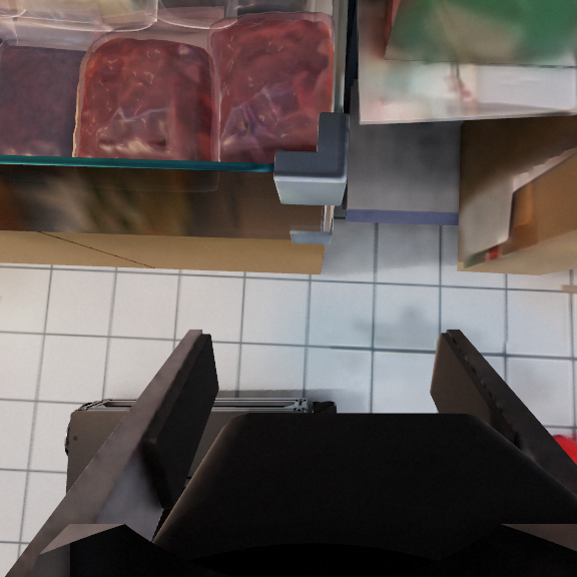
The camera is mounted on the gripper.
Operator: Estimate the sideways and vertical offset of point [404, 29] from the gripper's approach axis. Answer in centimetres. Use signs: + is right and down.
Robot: [9.3, -16.6]
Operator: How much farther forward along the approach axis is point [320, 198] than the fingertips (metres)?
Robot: 0.142
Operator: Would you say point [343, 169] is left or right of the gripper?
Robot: right
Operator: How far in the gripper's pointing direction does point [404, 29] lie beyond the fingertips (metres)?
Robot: 0.348
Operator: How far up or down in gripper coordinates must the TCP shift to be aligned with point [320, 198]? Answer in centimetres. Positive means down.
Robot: -2.7
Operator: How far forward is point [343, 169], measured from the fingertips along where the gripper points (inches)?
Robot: 4.7
